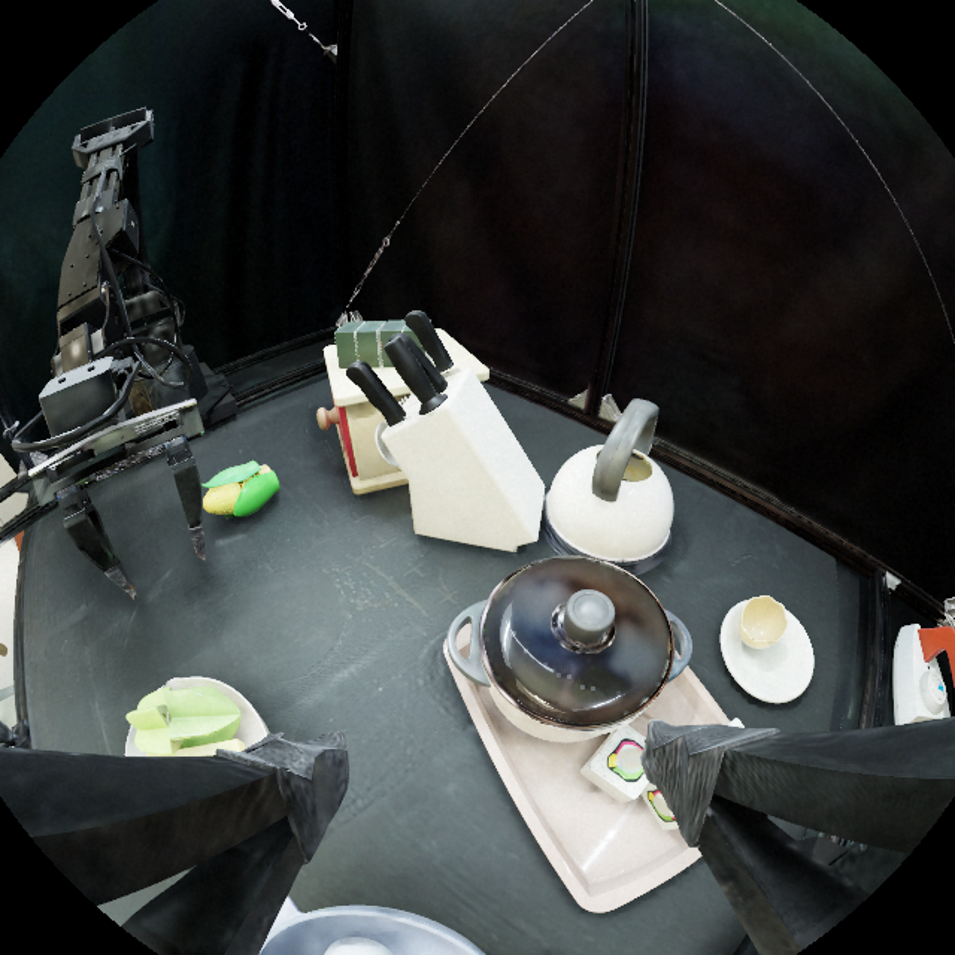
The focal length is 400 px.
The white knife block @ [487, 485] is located 229 mm from the end effector's fingertips.
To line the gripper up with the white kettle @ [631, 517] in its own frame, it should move 119 mm to the right and 37 mm up.
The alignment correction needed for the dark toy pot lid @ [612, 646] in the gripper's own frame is 68 mm to the right and 27 mm down.
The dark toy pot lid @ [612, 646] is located 141 mm from the end effector's fingertips.
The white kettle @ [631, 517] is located 259 mm from the end effector's fingertips.
